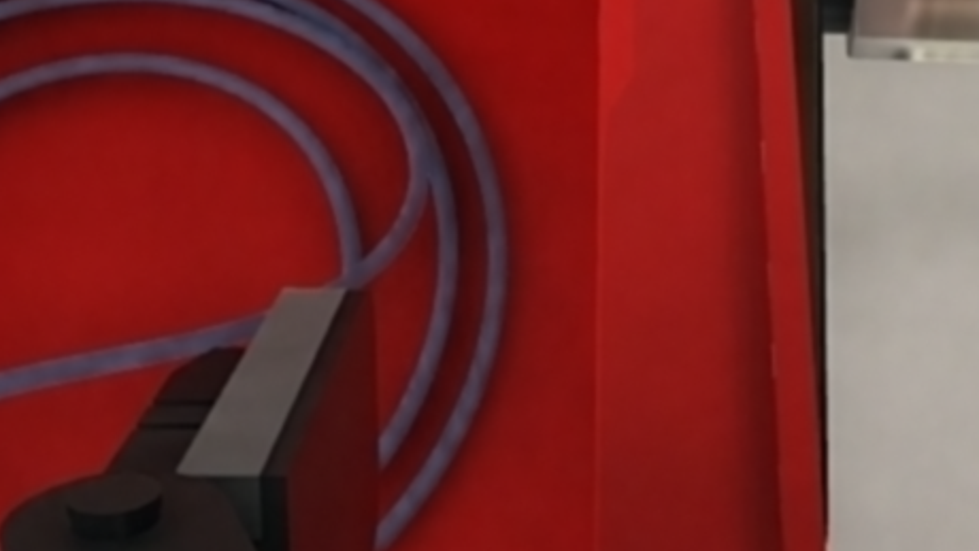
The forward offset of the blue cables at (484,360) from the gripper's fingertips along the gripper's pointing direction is 4.4 inches.
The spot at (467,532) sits 4.7 inches from the gripper's fingertips.
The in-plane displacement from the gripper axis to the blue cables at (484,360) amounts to 1.1 inches to the left and 1.5 inches down.
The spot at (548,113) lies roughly 5.6 inches from the fingertips.
